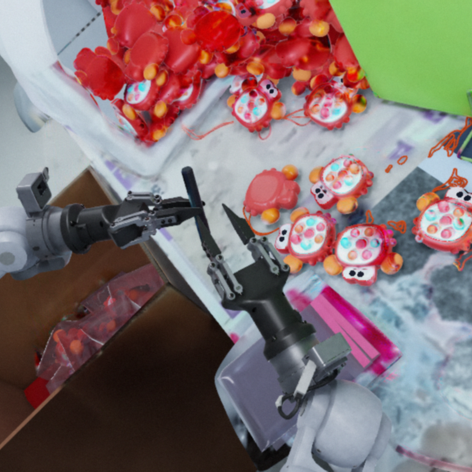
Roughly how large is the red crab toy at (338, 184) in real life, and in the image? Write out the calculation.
Real span ≈ 9.7 cm
Edges: (318, 204), (362, 161)
Span in the image = sqrt((362 - 318)^2 + (204 - 161)^2) = 62 px
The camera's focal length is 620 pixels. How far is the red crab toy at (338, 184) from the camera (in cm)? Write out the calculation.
Depth = focal length * real span / span in the image = 620 * 9.7 / 62 = 97.0 cm
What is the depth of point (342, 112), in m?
1.06
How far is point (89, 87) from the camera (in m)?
1.10
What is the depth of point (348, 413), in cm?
66.9
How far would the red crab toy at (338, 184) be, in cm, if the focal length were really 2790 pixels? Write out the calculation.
Depth = focal length * real span / span in the image = 2790 * 9.7 / 62 = 436.5 cm
